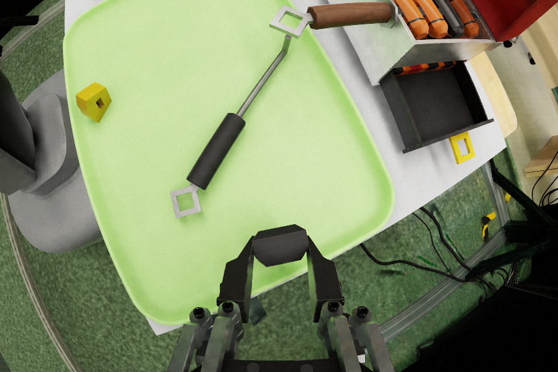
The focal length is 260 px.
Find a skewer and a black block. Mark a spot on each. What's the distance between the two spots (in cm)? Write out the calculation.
Skewer: pixel (349, 15), depth ~ 15.7 cm
Black block: pixel (274, 245), depth ~ 15.6 cm
Difference across the image ~ 16.9 cm
Depth difference = 15.7 - 15.6 = 0.1 cm
Straight-line distance = sqrt(difference across the image**2 + depth difference**2) = sqrt(16.9**2 + 0.1**2) = 16.9 cm
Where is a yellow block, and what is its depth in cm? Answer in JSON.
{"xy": [92, 102], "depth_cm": 18.9}
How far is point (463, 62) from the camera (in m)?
0.23
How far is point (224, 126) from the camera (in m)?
0.21
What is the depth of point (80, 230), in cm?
53.9
